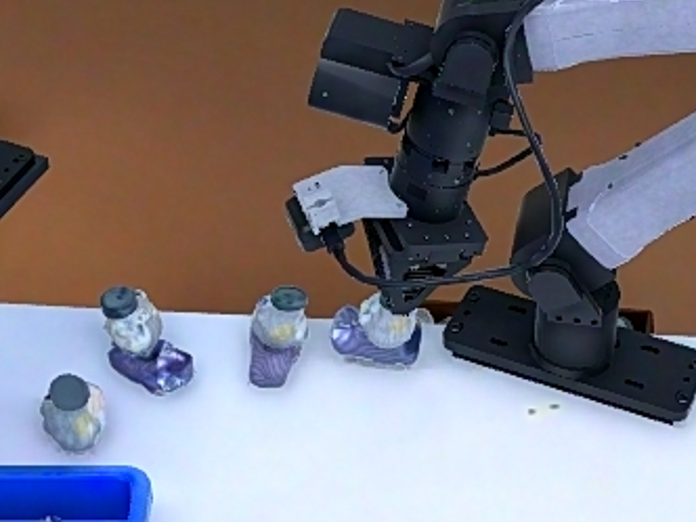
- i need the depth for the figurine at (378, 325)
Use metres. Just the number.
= 1.24
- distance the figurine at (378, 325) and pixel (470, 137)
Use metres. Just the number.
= 0.19
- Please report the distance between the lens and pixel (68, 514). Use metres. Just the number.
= 1.15
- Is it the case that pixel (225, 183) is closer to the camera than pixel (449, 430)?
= No.
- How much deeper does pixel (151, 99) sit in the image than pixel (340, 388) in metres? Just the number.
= 1.56
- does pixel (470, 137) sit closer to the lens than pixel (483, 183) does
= Yes.
